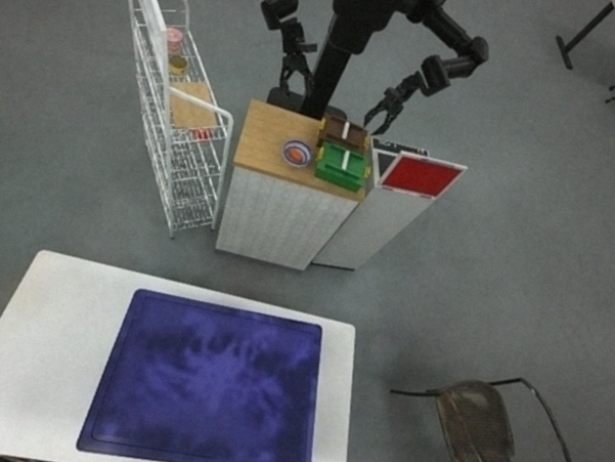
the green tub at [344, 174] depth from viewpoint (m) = 1.53
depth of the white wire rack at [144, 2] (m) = 1.29
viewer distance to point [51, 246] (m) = 1.99
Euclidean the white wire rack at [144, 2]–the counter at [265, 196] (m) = 0.83
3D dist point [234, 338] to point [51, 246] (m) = 1.53
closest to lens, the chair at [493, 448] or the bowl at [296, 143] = bowl
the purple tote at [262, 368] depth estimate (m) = 1.00
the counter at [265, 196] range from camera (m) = 1.66
